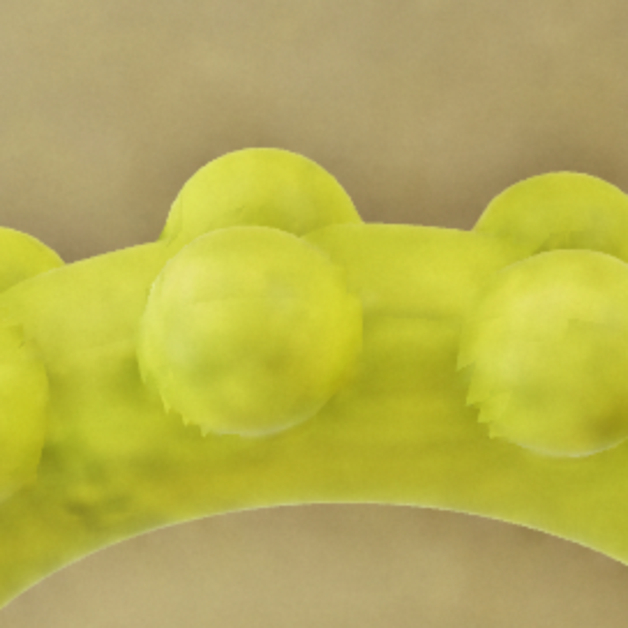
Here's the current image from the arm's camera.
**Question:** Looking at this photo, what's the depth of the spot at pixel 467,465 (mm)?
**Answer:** About 62 millimeters from the camera.

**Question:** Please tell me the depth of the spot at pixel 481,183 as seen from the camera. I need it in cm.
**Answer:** Somewhere near 9 centimeters.

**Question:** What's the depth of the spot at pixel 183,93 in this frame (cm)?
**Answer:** The camera is 9 centimeters from the spot at pixel 183,93.

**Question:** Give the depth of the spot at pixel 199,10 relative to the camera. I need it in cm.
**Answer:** The depth is 9 centimeters.

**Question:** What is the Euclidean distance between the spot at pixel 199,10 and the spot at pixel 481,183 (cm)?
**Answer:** It comes to 2 centimeters.

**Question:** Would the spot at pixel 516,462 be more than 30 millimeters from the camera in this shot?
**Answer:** Yes.

